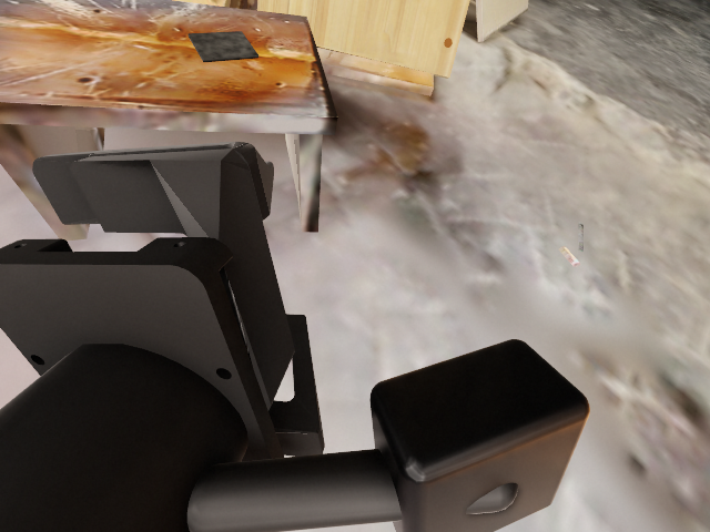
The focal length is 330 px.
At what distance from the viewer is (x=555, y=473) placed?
0.07 m

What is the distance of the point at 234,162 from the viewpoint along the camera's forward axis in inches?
3.01

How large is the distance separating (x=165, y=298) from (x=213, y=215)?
0.069 feet

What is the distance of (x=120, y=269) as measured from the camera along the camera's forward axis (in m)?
0.07

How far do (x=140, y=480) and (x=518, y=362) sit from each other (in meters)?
0.08

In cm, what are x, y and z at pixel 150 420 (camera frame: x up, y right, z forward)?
(-3.3, -4.4, 7.0)

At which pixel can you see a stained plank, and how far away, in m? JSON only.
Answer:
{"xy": [331, 67], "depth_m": 0.723}

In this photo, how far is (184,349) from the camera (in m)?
0.08

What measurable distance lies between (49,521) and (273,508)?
0.121 feet

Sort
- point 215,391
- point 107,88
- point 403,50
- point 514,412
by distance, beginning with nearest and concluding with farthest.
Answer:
point 514,412 < point 215,391 < point 107,88 < point 403,50

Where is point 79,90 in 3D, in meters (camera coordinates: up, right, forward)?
(0.157, -0.246, 0.295)

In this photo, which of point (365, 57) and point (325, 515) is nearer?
point (325, 515)

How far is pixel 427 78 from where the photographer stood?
2.494ft

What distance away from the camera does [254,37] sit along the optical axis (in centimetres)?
40.0

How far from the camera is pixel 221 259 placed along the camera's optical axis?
2.90 inches

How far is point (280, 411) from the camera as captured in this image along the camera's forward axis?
149 mm

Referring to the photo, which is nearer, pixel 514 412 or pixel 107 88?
pixel 514 412

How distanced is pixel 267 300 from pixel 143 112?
0.997 feet
